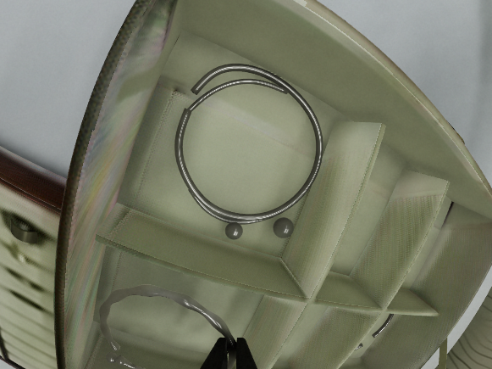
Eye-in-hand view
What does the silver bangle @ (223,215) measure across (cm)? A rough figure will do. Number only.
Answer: 7
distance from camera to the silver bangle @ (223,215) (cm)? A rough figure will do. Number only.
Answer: 11
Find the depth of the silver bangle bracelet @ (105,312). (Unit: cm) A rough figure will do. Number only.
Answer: 8
